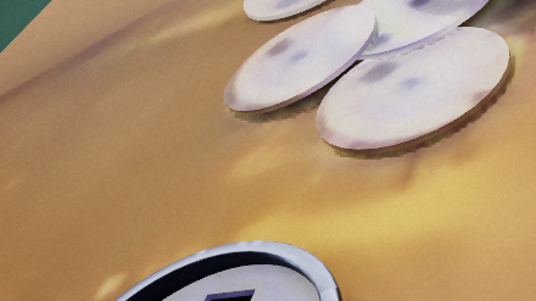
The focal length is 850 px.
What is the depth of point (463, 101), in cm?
20.6
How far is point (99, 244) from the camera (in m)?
0.238
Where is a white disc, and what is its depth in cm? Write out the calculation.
Pixel: (431, 104)
Edges: (316, 128), (510, 59)
Apparent span = √((510 - 316)² + (128 - 59)²) = 206 px
Real span ≈ 5.2 cm
Distance = focal length × real span / apparent span = 850 × 5.2 / 206 = 21.5 cm
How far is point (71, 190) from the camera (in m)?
0.274
